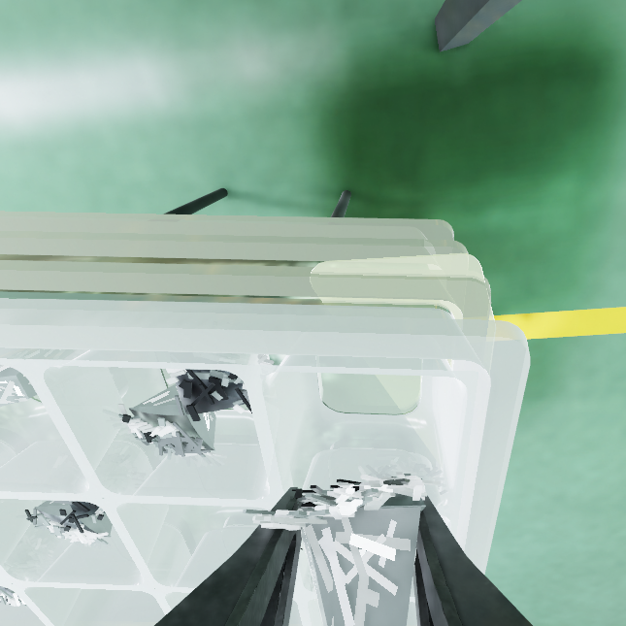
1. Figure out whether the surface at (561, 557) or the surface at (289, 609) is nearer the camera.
the surface at (289, 609)
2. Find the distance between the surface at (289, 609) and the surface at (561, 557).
185.8 cm
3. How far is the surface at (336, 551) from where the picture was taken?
10.6 cm
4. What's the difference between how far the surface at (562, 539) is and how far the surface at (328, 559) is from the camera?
120.1 cm
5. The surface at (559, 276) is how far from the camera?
67.0 cm
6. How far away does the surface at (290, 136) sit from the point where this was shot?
61.2 cm
